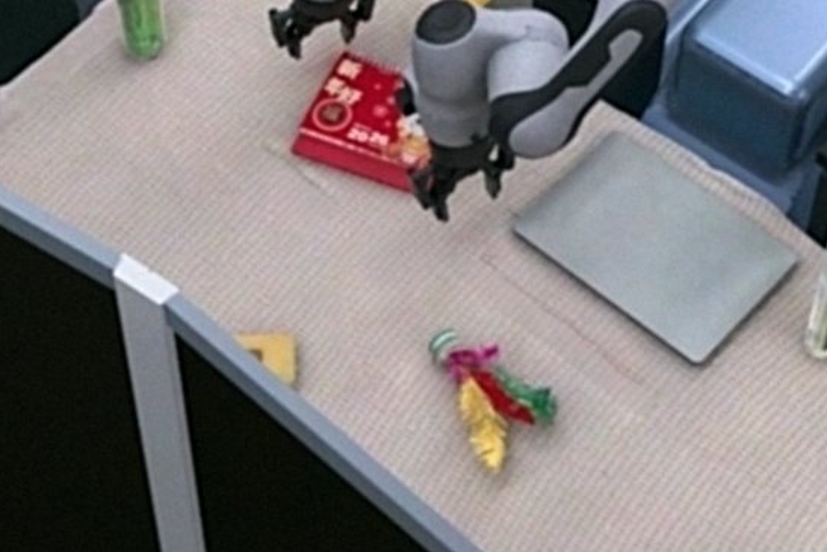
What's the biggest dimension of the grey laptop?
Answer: About 0.30m
